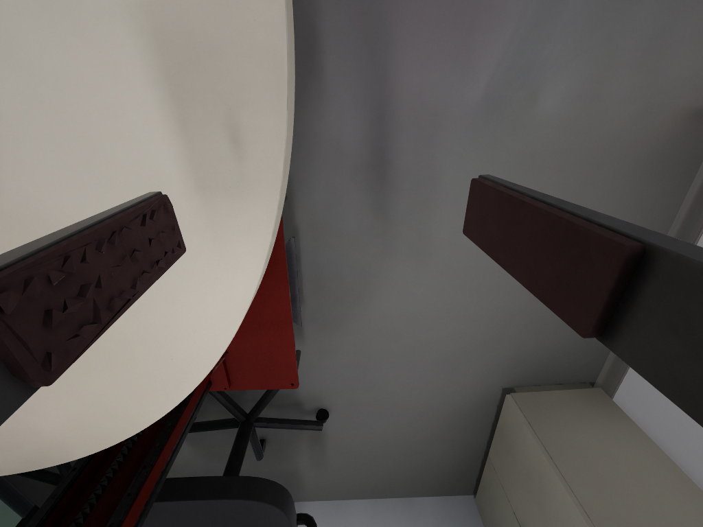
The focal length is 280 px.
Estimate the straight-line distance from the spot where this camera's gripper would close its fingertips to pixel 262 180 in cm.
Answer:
9.6

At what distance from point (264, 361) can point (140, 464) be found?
320 millimetres

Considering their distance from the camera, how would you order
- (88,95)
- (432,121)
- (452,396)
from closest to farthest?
(88,95) → (432,121) → (452,396)

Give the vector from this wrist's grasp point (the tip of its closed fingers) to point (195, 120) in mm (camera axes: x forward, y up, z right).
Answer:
(62, 63, -78)

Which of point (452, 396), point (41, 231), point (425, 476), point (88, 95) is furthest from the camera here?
point (425, 476)

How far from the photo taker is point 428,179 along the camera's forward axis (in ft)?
2.774

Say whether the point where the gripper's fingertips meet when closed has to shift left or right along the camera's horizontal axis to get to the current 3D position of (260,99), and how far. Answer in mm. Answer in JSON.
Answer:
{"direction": "left", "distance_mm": 41}

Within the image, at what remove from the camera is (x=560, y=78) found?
742 mm

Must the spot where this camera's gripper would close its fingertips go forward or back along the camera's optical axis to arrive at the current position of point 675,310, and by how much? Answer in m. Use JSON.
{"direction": "back", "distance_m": 0.052}

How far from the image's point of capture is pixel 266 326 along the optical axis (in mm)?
738

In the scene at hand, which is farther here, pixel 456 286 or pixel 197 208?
pixel 456 286

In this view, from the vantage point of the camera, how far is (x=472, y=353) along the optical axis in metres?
1.167

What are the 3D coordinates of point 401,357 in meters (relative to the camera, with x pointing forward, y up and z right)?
(1.162, -0.389, 0.207)

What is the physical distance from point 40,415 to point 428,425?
1451 millimetres

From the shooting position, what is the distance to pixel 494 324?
110.4cm

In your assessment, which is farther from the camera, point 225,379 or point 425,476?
point 425,476

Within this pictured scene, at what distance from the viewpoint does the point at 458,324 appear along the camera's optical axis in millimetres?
1096

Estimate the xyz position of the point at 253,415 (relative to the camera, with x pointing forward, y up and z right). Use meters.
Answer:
(1.101, -0.598, -0.385)

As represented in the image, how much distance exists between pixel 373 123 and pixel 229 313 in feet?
2.362

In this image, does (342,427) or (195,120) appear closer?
(195,120)

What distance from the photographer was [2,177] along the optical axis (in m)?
0.163

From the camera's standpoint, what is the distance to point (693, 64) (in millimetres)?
739

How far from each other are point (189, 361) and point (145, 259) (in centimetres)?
19.4

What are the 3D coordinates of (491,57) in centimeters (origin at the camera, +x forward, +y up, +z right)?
(71.5, 52.7, 35.9)

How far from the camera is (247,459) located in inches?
56.54

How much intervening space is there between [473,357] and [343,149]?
977mm

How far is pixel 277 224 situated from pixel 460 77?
2.565 ft
